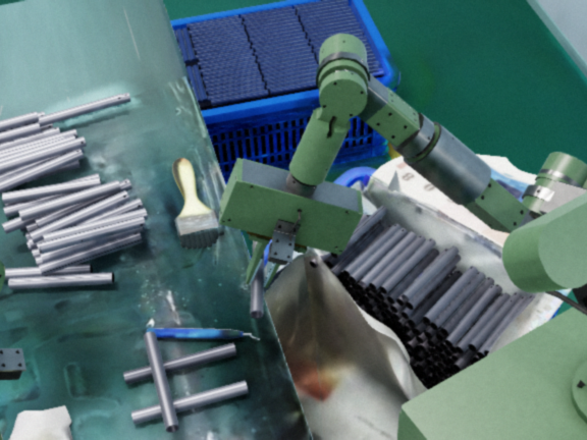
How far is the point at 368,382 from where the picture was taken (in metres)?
1.719

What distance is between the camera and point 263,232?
1.110m

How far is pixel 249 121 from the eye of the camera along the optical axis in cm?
235.5

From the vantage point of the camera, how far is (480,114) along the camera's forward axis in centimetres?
269.0

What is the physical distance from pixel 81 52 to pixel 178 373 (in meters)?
0.703

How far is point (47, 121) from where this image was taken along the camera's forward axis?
1.465m

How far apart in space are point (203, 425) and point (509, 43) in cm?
211.3

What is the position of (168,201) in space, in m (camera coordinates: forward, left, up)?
(1.371, 0.182, 0.027)

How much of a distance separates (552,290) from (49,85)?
1.180 meters

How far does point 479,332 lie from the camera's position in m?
1.502

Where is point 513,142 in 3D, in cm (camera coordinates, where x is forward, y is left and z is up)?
(260.6, -60.7, 21.6)

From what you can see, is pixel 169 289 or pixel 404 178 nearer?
pixel 169 289

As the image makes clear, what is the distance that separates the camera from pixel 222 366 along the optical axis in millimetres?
1170

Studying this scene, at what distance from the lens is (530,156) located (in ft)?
8.411

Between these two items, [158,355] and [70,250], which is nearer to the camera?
[158,355]

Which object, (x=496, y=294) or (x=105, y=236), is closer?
(x=105, y=236)

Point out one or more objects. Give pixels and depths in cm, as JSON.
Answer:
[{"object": "brush", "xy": [199, 219], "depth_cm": 132.4}, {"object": "grey cylinder", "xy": [256, 293], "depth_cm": 115.6}]

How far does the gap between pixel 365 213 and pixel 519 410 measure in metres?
0.990
